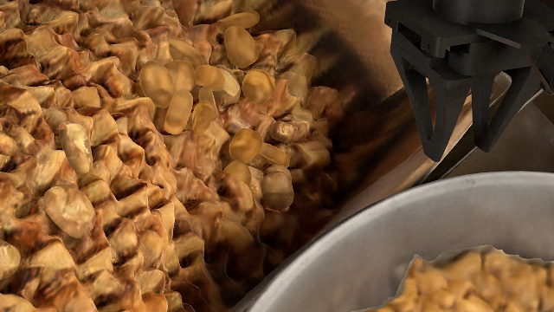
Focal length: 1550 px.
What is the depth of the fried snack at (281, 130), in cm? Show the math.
Actual size ≈ 2.0 cm
Edges: (273, 128), (297, 136)
Size in the image = √((297 - 273)² + (136 - 128)²) = 25 px
Distance = focal length × actual size / size in the image = 1550 × 2.0 / 25 = 124.0 cm
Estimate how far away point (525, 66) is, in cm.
98.3
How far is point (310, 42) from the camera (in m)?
1.226
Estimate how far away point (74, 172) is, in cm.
100.0
